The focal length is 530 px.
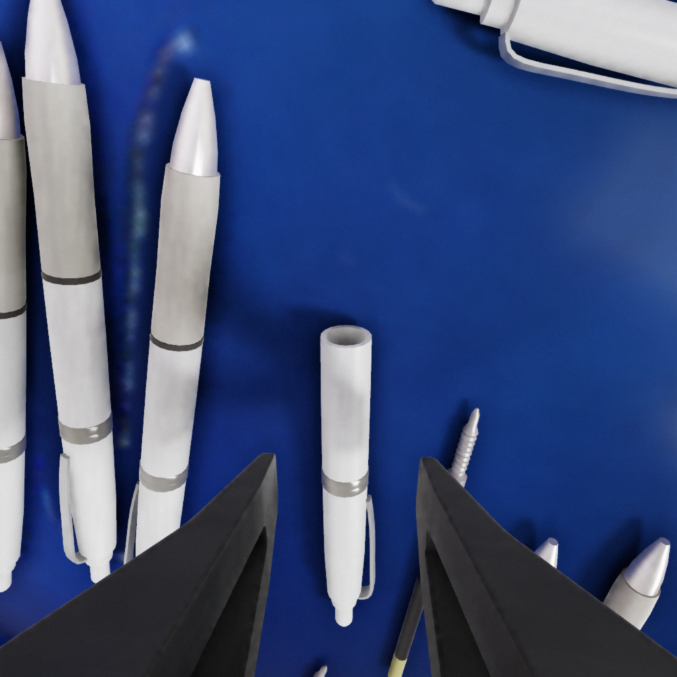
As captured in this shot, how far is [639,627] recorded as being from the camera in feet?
0.489

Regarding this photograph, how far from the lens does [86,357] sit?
0.382 feet

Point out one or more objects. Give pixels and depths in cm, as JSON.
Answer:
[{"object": "pen", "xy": [86, 403], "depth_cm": 12.1}, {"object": "black refill", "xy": [406, 633], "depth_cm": 16.4}]

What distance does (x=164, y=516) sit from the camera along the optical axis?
0.136 meters

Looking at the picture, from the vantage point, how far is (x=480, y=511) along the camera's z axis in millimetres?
82

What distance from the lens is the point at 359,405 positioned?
0.390ft

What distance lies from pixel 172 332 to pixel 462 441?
74 mm

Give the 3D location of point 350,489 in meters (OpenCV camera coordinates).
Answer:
(0.003, 0.037, 0.129)

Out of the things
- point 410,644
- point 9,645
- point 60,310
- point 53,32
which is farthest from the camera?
point 410,644

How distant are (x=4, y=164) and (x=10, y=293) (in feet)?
0.089

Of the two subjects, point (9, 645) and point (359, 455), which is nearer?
point (9, 645)

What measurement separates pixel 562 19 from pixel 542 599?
3.34 inches

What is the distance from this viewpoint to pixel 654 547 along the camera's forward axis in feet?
0.464

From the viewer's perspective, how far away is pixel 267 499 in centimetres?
9.9

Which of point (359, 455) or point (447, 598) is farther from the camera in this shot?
point (359, 455)

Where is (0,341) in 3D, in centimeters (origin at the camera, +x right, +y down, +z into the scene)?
(-7.4, 0.1, 11.5)

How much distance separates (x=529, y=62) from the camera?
8.9 centimetres
